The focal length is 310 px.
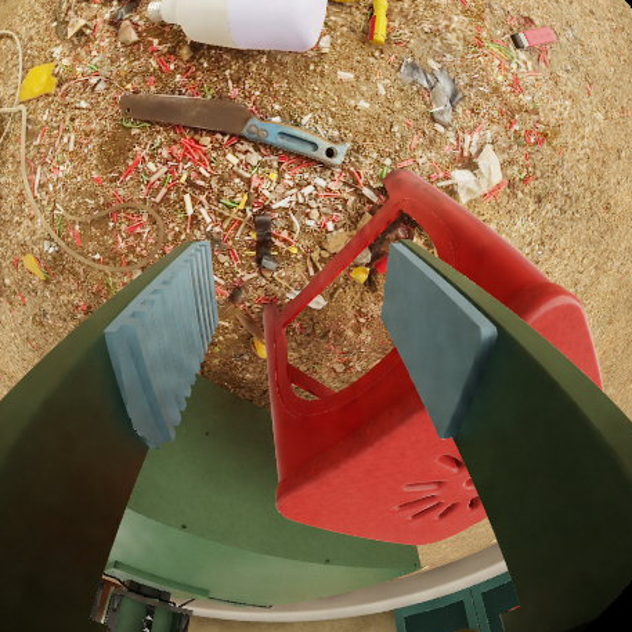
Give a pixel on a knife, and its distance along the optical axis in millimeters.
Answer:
[230,119], 257 millimeters

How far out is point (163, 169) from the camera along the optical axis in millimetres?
283

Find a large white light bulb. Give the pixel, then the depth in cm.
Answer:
(298,7), 14.8 cm

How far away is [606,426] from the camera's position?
0.02 m

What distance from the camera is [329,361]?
0.43 metres

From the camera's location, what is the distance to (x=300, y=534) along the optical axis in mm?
265

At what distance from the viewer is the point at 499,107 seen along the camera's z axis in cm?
26.8

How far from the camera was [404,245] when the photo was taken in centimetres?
7.5

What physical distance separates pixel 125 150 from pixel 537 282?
39.0 cm

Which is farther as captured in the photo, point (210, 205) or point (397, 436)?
point (210, 205)

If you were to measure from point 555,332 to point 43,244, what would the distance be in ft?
1.76

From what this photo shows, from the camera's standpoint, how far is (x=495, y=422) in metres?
0.04

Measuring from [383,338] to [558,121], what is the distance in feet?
1.33

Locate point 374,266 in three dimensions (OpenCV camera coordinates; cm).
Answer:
(7.0, -5.9, 36.1)

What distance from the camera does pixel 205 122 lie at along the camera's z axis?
257 mm

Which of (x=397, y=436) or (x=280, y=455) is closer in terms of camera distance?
(x=397, y=436)

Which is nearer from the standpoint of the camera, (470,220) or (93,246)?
(470,220)

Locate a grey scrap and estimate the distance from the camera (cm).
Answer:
[411,72], 24.8 cm

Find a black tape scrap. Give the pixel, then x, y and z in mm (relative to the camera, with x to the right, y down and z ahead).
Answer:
(262,259), at (-62, -65, 345)

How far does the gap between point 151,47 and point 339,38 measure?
8.14 inches

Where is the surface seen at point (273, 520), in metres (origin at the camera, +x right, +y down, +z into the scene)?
(-0.038, 0.205, 0.260)
